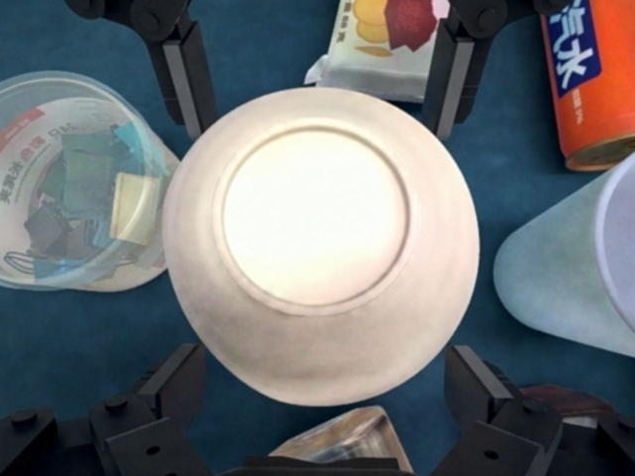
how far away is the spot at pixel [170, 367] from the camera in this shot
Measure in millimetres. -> 119 mm
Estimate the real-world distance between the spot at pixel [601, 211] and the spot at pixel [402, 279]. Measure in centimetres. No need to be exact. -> 8 cm
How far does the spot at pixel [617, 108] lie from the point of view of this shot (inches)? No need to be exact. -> 8 in
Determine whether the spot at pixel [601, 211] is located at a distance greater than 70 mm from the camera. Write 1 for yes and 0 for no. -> 1
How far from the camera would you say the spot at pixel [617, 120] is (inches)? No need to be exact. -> 8 in
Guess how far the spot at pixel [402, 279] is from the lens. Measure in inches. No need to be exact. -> 4 in
